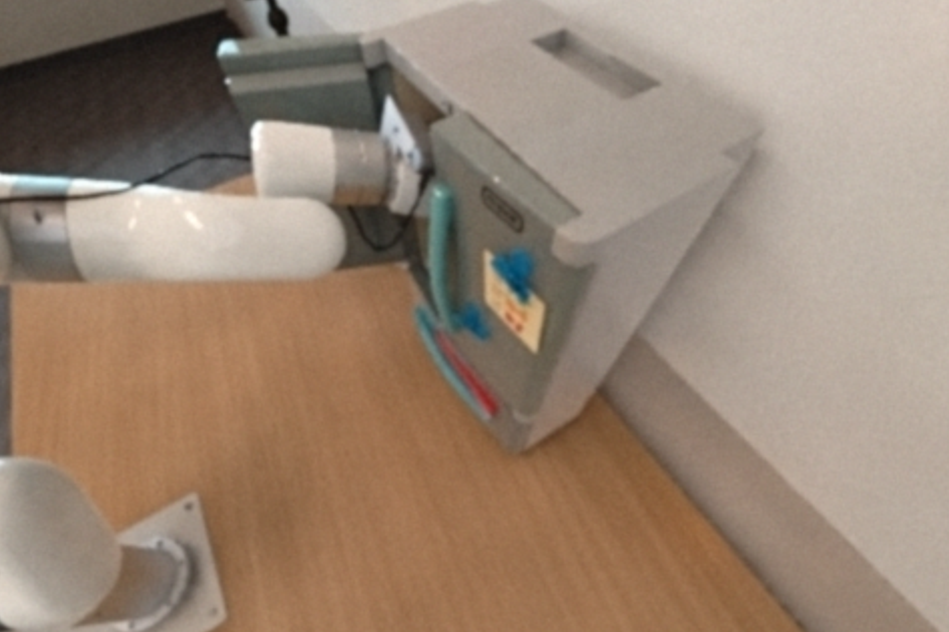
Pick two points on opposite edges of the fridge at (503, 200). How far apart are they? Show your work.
Physical size ~ 51.4 cm
Opposite edges: (255, 38), (654, 299)
Apparent size = sqrt((654 - 255)**2 + (299 - 38)**2) = 477 px
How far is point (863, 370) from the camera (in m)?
0.39
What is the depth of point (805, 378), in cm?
44.5
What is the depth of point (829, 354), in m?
0.41
